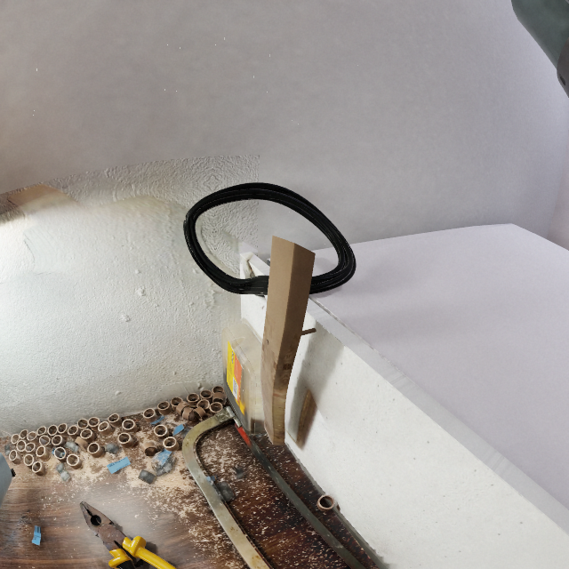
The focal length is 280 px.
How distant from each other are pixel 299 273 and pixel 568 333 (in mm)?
341

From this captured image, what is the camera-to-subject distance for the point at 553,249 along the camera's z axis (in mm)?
539

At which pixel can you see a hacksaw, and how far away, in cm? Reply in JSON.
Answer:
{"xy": [188, 442], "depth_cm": 33.4}

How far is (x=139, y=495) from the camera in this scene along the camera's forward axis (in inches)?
10.06

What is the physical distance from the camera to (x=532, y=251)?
48.4cm

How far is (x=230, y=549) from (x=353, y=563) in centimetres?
13.8

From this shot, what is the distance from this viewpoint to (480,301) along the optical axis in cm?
27.0

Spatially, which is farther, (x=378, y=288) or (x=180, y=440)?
(x=180, y=440)

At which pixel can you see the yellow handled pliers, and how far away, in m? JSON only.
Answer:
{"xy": [110, 540], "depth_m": 0.179}

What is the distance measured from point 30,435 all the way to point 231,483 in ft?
1.09

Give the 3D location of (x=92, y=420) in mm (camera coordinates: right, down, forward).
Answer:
(-298, 211, 331)

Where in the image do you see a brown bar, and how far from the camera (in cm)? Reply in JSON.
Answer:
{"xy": [284, 343], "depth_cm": 19.2}

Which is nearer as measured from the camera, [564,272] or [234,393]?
[234,393]

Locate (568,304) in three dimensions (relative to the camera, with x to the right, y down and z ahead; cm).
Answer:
(43.0, 3.0, 27.3)

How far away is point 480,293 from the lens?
0.29 metres

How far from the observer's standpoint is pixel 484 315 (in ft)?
0.81

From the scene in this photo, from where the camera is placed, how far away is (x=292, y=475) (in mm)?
311

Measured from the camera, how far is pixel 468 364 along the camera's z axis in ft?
0.60

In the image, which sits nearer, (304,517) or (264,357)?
(264,357)

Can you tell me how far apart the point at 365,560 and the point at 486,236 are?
0.65 metres
